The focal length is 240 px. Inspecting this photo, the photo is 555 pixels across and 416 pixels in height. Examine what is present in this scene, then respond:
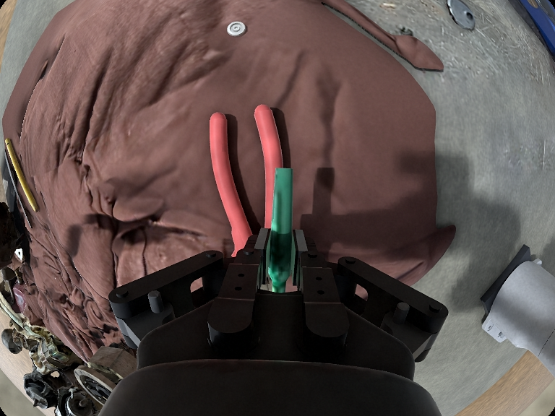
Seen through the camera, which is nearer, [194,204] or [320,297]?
[320,297]

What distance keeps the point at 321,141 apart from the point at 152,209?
0.534ft

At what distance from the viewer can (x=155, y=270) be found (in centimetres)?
21.0

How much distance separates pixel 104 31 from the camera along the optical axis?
0.510 ft

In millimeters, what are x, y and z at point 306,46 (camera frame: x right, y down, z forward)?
(26, -147, 179)

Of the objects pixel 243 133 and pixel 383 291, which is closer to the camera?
pixel 383 291

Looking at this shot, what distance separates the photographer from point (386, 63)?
197mm

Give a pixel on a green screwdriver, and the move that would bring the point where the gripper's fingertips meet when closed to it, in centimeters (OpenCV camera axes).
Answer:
(282, 178), offset (0.1, -4.3, -1.3)

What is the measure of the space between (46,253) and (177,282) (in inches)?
15.28

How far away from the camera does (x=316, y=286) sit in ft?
0.259

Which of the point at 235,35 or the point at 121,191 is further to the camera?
the point at 121,191

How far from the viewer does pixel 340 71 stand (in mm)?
186

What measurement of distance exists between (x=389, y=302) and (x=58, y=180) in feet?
1.121

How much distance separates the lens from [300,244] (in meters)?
0.130

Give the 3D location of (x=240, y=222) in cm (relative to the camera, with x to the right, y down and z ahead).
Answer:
(-3.0, 1.2, 18.6)

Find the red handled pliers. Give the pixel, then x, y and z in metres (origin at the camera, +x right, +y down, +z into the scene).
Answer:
(230, 207), at (-0.037, 0.000, 0.183)

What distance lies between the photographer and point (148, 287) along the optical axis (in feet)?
0.254

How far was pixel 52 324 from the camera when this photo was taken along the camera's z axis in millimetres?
292

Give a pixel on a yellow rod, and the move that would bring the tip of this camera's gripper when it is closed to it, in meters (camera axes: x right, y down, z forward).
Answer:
(18, 173), offset (-0.419, -0.080, 0.056)

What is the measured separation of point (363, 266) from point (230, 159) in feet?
0.437
